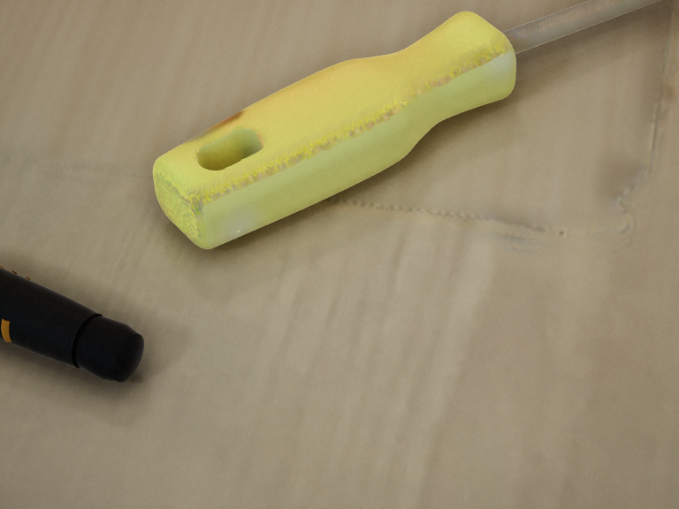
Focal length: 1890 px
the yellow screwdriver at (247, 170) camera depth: 16 inches
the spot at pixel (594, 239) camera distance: 16 inches
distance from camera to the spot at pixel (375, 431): 15 inches
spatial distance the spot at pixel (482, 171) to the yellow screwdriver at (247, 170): 2 inches
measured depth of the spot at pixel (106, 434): 15 inches
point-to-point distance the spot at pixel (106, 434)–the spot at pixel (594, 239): 4 inches
